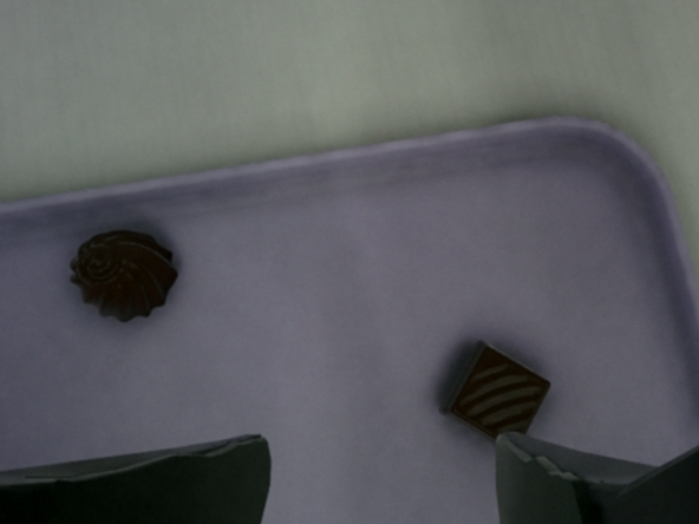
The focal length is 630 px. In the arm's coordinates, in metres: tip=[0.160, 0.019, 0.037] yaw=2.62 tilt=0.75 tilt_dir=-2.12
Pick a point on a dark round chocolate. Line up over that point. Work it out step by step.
Dark round chocolate: pixel (112, 257)
Spot straight below the gripper: (393, 407)
Gap right in the image: about -0.084 m
Gap up in the image: about 0.043 m
Image right, in the arm's axes = (cos(yaw), sin(yaw)) = (cos(2.62), sin(2.62)) = (-0.867, 0.498)
Image up, in the arm's axes = (-sin(yaw), cos(yaw)) = (-0.498, -0.867)
Move = gap right * image right + gap up * image up = -0.084 * (-0.867, 0.498) + 0.043 * (-0.498, -0.867) = (0.051, -0.079) m
Target = tip + move = (0.160, 0.019) + (0.051, -0.079) = (0.211, -0.060) m
Length of the move = sqrt(0.051^2 + (-0.079)^2) = 0.094 m
Lined up before the move (within 0.02 m)? 0.094 >= 0.02, so no
